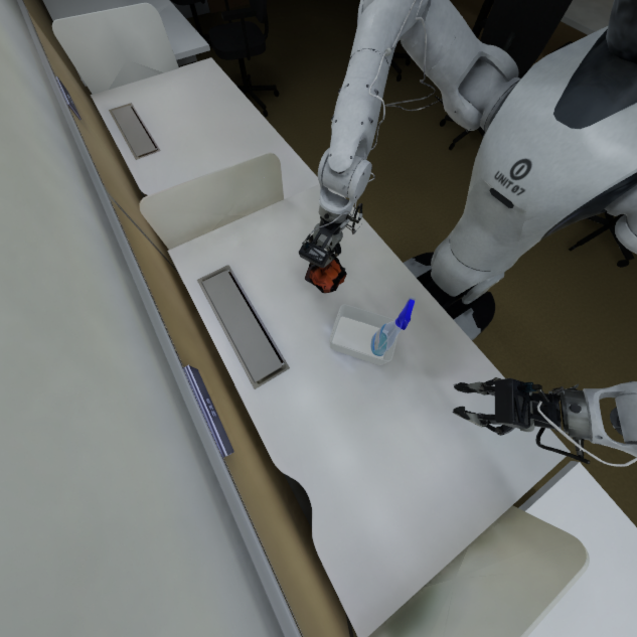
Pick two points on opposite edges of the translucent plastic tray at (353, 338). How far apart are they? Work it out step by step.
Real size ≈ 16.6 cm
Edges: (357, 358), (372, 312)
Size in pixels = √((372 - 357)² + (358 - 312)²) = 48 px
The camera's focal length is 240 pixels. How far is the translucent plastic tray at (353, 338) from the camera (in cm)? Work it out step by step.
Distance = focal length · real size / size in pixels = 240 · 16.6 / 48 = 83.0 cm
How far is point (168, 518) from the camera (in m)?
0.33
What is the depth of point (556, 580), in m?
0.49
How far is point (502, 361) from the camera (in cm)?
161.4
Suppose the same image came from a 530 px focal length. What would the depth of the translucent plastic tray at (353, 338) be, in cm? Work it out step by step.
Distance = focal length · real size / size in pixels = 530 · 16.6 / 48 = 183.3 cm
